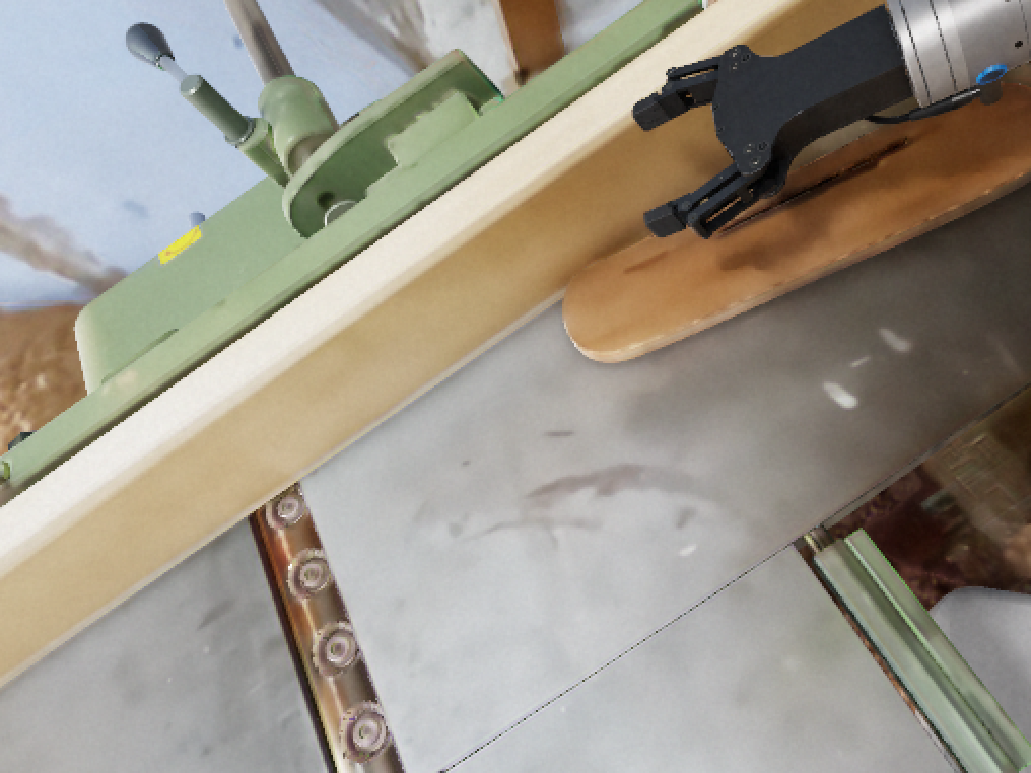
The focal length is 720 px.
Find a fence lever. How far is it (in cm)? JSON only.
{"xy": [214, 106], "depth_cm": 59.1}
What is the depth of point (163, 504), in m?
0.551
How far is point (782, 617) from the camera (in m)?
0.464
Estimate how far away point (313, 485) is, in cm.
60.9
